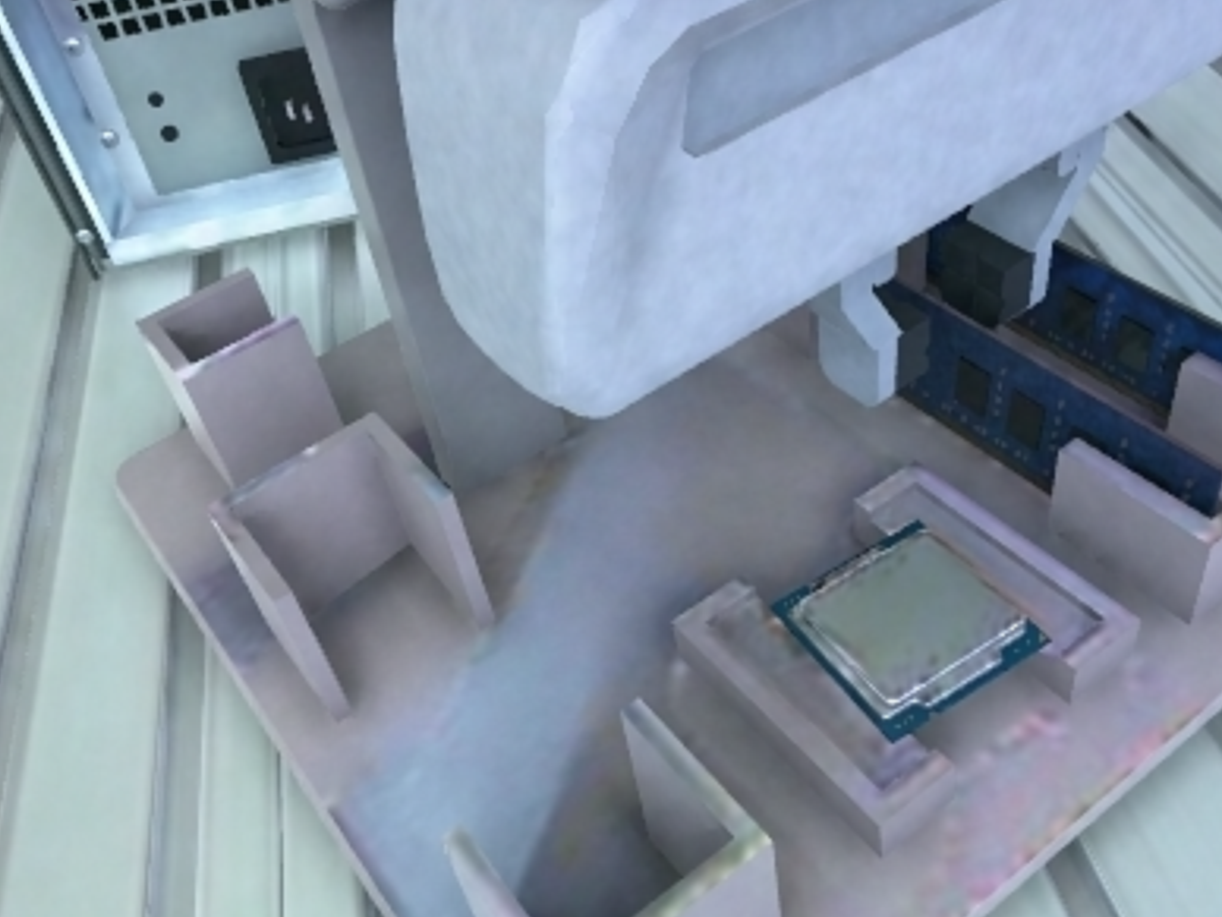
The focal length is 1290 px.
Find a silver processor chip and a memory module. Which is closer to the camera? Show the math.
Silver processor chip: pixel (946, 622), depth: about 23.7 cm
Memory module: pixel (1103, 300), depth: about 28.1 cm
Depths: 23.7 < 28.1
Closer: silver processor chip
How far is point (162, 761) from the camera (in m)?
0.269
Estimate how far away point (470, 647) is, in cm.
26.7
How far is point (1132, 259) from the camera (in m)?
0.338
